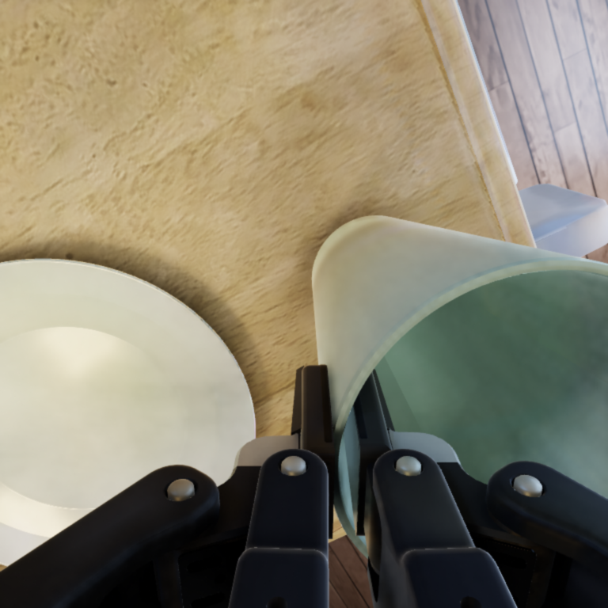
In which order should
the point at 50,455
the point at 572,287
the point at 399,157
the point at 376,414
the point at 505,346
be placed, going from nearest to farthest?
the point at 376,414 → the point at 572,287 → the point at 505,346 → the point at 399,157 → the point at 50,455

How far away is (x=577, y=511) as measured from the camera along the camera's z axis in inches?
3.07

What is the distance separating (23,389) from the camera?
24.3 centimetres

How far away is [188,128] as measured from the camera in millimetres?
215

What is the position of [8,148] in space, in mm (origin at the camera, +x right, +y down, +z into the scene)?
(-120, -63, 210)

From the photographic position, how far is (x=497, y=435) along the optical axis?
0.167 metres

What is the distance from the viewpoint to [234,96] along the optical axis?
0.212 meters

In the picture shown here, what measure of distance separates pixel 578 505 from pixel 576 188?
1.242 m

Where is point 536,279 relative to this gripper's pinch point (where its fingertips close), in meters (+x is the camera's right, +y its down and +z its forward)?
(0.059, -0.032, 0.015)

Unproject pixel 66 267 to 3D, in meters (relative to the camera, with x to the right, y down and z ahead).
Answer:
(-0.098, -0.015, 0.214)

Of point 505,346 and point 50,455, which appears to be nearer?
point 505,346

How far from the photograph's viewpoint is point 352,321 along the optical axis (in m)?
0.123

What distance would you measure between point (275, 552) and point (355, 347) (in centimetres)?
5.2

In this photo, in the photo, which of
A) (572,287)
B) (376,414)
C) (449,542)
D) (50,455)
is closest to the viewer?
(449,542)

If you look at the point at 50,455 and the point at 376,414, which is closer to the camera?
the point at 376,414

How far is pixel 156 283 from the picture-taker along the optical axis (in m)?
0.237

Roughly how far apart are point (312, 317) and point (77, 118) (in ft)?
0.433

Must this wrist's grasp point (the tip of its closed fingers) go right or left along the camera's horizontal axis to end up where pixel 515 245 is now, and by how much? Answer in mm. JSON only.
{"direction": "right", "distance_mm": 40}

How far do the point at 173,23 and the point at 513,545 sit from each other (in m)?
0.207

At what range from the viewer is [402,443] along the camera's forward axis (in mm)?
103

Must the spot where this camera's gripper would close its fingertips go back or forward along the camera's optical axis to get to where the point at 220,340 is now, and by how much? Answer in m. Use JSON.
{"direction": "forward", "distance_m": 0.097}

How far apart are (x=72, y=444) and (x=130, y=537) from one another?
206mm

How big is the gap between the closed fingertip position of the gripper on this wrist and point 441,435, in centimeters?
5.9

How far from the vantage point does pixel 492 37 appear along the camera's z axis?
101.9cm

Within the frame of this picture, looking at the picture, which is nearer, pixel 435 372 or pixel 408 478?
pixel 408 478

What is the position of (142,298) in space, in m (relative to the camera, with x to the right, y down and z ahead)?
(-0.070, -0.003, 0.224)

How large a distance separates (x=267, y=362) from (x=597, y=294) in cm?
16.2
